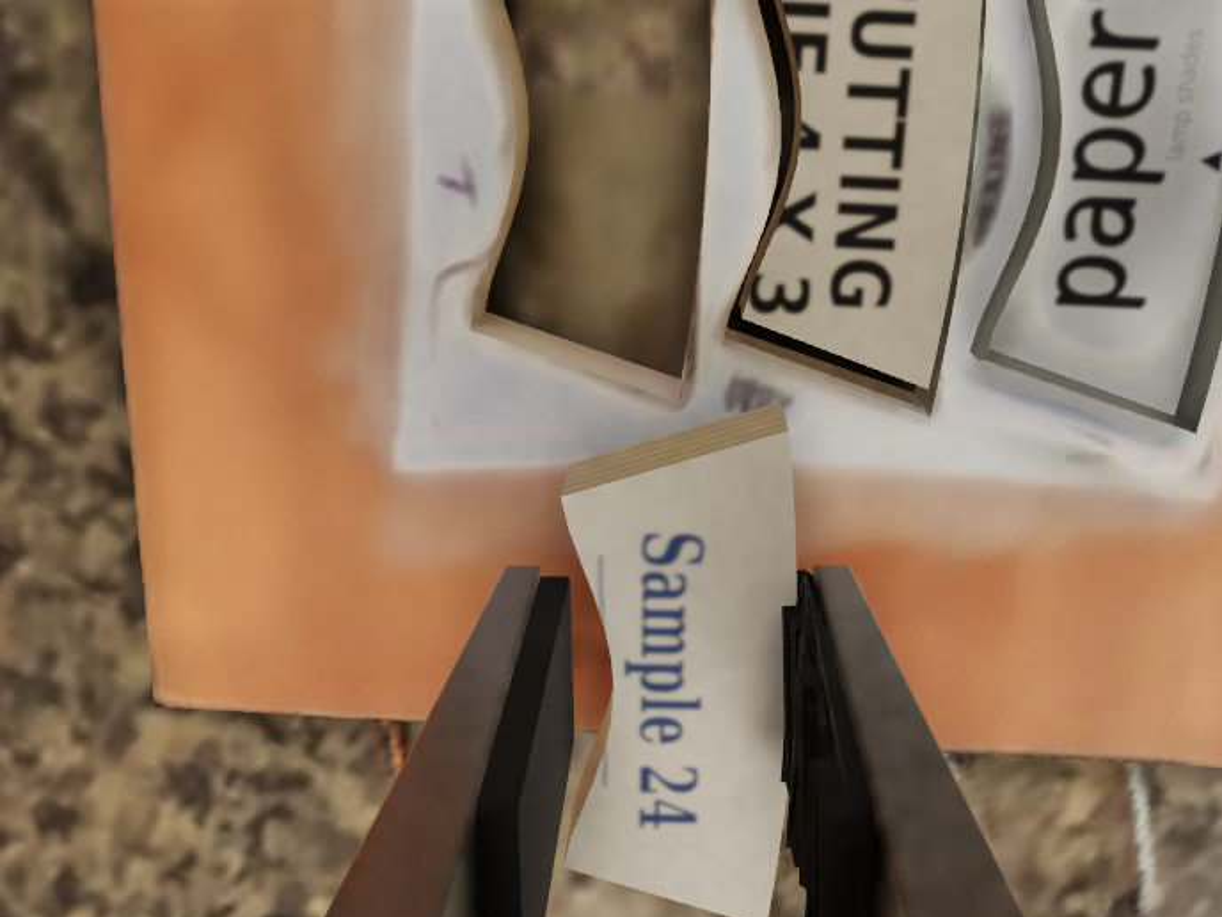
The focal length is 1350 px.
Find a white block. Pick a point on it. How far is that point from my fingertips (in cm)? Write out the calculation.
Where the fingertips would meet: pixel (677, 657), depth ≈ 14.3 cm
White block: pixel (647, 825), depth ≈ 14.0 cm
Forward = object depth - fingertip depth = 14.0 - 14.3 = -0.3 cm
Right of the fingertips ≈ -0.3 cm
Down from the fingertips ≈ 1.7 cm
Total distance = sqrt(forward^2 + right^2 + down^2) = sqrt((-0.3)^2 + (-0.3)^2 + 1.7^2) = 1.8 cm
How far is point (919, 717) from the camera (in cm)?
10.7
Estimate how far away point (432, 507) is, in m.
0.159
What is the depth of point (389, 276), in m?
0.151
